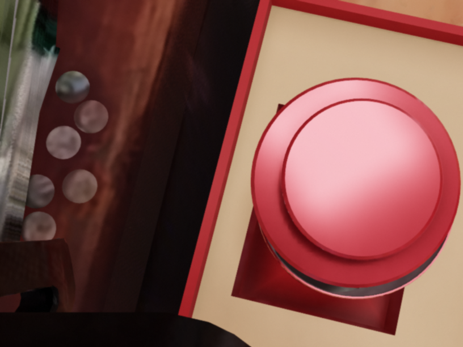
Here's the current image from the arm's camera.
Estimate the red lid at [339, 196]'s real width, not how big it looks in the image.
(A) 0.047 m
(B) 0.095 m
(B)
Let's figure out how wide the round grey disc at [63, 141] is.
0.024 m
What distance is the red lid at [339, 196] from the camera at?
(A) 0.202 m
(B) 0.362 m
(C) 0.112 m
(A)
